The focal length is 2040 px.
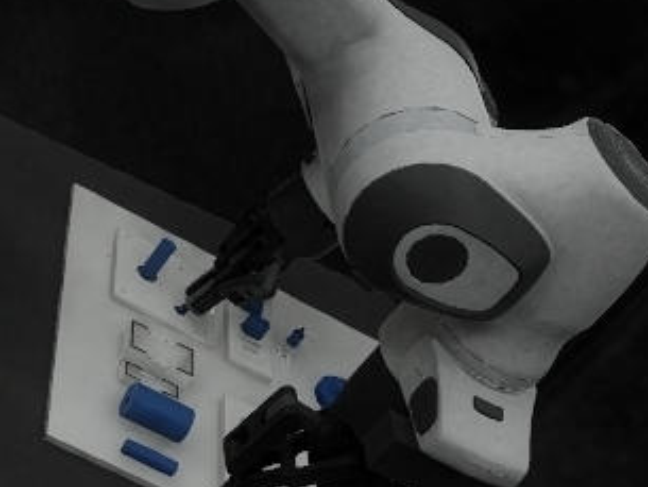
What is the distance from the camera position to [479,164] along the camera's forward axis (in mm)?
1055

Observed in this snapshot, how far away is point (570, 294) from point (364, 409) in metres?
0.147

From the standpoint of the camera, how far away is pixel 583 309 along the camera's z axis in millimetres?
1106

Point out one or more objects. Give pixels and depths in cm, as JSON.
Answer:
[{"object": "large blue cylinder", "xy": [134, 409], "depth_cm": 175.0}]

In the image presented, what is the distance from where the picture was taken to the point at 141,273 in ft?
6.354

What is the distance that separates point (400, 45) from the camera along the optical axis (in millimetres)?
1121

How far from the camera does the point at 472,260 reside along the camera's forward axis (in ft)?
3.472

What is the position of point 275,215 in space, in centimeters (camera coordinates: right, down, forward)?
(-4.4, -2.5, 184.7)

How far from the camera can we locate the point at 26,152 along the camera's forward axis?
6.583 ft

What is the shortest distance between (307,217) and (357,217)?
77.9 cm

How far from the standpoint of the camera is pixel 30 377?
1.743 meters

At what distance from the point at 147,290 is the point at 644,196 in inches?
35.80

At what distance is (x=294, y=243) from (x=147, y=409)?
0.210 meters

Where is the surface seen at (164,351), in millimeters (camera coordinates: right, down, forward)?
(-146, 99, 1865)

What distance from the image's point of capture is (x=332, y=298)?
215.3cm
